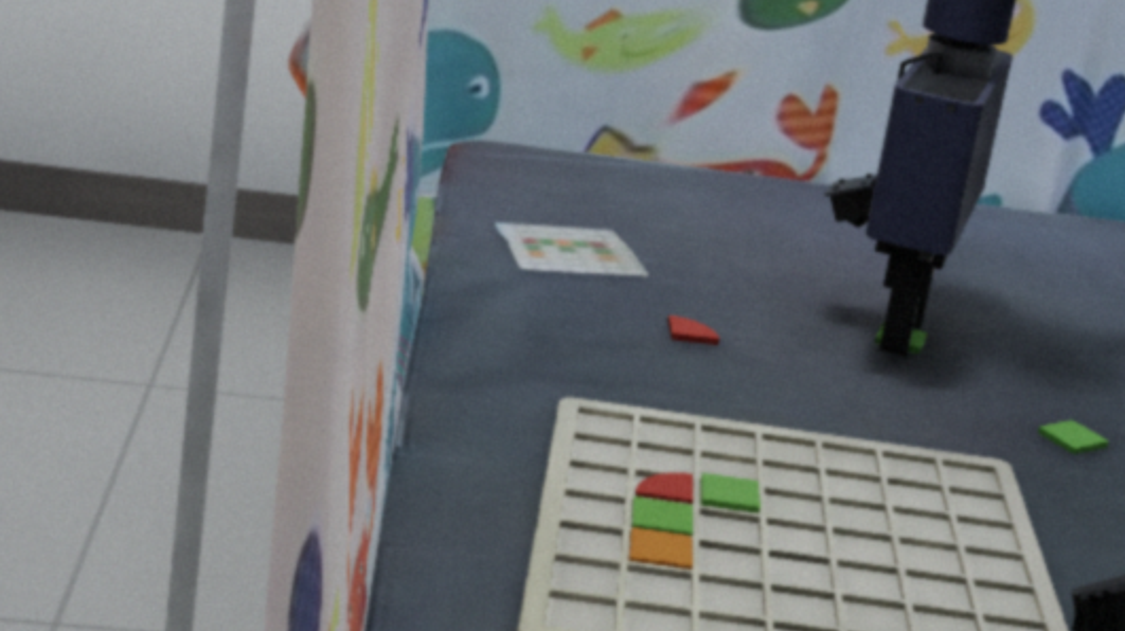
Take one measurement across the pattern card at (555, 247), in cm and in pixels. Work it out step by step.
True span ~ 7.5 cm
Opposite edges: (510, 245), (633, 253)
Span in pixels = sqrt((633 - 510)**2 + (253 - 245)**2) = 123 px
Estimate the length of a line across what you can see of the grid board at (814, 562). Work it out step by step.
True span ~ 22.5 cm
Opposite edges: (536, 523), (1057, 597)
Span in pixels = sqrt((1057 - 536)**2 + (597 - 523)**2) = 526 px
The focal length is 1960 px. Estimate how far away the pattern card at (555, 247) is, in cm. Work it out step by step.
Depth = focal length * true span / span in pixels = 1960 * 7.5 / 123 = 119.5 cm
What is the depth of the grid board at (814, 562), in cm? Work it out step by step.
Depth = focal length * true span / span in pixels = 1960 * 22.5 / 526 = 83.8 cm
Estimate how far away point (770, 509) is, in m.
0.884
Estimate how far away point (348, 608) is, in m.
0.665
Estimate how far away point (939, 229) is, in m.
1.021
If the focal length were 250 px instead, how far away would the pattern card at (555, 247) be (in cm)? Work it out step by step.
Depth = focal length * true span / span in pixels = 250 * 7.5 / 123 = 15.2 cm
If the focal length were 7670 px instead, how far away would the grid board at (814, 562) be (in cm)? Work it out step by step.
Depth = focal length * true span / span in pixels = 7670 * 22.5 / 526 = 328.1 cm
